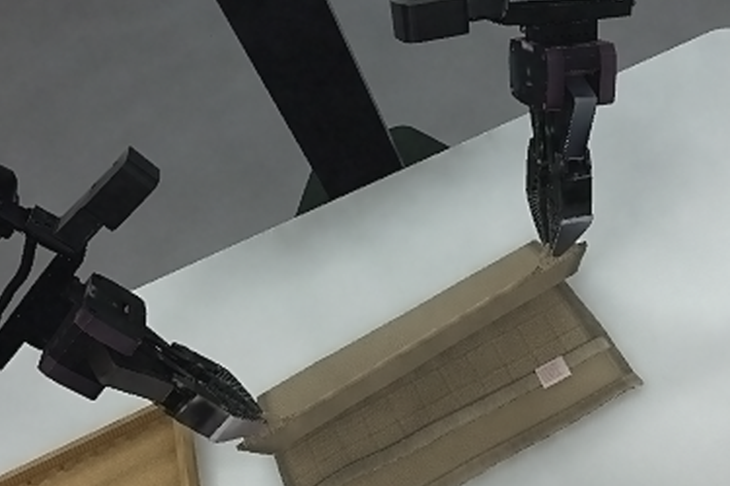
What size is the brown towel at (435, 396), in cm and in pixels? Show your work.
Real size ≈ 33.5 cm
Opposite edges: (283, 483), (589, 310)
Size in pixels = √((589 - 283)² + (483 - 310)²) = 352 px
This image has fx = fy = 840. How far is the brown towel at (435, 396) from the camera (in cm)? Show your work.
Distance from the camera = focal length × real size / size in pixels = 840 × 33.5 / 352 = 79.9 cm
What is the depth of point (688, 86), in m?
0.980
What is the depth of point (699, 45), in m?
1.021
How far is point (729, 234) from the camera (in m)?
0.827
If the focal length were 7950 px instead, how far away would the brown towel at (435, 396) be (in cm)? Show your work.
Distance from the camera = focal length × real size / size in pixels = 7950 × 33.5 / 352 = 756.6 cm
